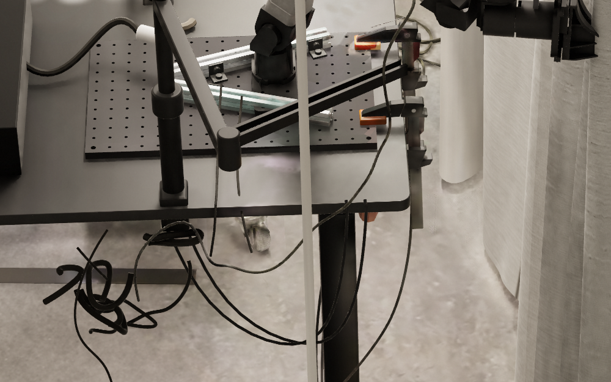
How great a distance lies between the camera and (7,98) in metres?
4.69

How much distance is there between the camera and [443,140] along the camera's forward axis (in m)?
6.28

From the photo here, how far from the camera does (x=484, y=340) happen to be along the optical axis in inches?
235.07

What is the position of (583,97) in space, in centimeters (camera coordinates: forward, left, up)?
(465.2, -42.9, 14.4)

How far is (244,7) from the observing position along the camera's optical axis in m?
5.04

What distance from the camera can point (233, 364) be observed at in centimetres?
593.4

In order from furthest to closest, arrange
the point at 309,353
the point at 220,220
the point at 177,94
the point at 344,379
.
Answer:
1. the point at 220,220
2. the point at 344,379
3. the point at 177,94
4. the point at 309,353

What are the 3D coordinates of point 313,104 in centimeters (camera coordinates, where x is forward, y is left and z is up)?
(414.4, -1.1, 11.9)

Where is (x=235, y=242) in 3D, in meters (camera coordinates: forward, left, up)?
(6.237, 0.145, -0.107)

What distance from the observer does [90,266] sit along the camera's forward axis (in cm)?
469.3

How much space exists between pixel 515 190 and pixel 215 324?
0.66 metres

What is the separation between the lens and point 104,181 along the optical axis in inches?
183.87

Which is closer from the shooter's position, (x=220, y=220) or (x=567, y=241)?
(x=567, y=241)

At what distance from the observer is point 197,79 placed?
4248mm

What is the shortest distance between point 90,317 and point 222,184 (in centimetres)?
145.9

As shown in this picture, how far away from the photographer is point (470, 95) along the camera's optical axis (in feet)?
20.37

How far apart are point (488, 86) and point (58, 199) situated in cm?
149.5

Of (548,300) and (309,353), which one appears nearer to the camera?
(309,353)

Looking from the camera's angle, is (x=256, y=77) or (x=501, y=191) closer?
(x=256, y=77)

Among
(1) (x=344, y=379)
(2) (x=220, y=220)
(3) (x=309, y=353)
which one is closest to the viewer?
(3) (x=309, y=353)

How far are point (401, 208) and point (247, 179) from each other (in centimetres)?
24.5

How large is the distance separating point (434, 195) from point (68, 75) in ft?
5.25

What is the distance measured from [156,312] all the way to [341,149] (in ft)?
1.32
